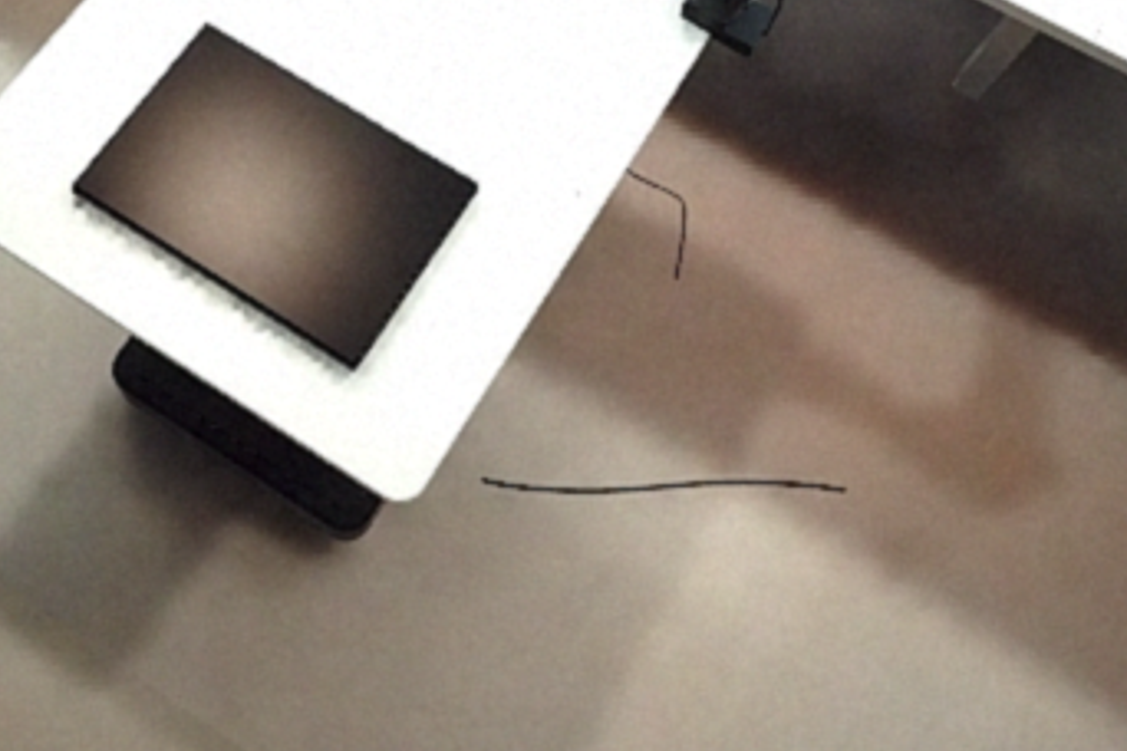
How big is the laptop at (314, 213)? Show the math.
Actual span ≈ 38.1 cm
Opposite edges: (139, 102), (418, 279)
Span in the image = √((418 - 139)² + (279 - 102)²) = 330 px
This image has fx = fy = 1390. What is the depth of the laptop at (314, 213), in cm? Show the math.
Depth = focal length × actual span / span in the image = 1390 × 38.1 / 330 = 160.5 cm
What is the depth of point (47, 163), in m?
1.581
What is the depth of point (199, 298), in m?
1.522
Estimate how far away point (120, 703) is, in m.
2.069
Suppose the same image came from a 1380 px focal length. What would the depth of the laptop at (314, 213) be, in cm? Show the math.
Depth = focal length × actual span / span in the image = 1380 × 38.1 / 330 = 159.3 cm
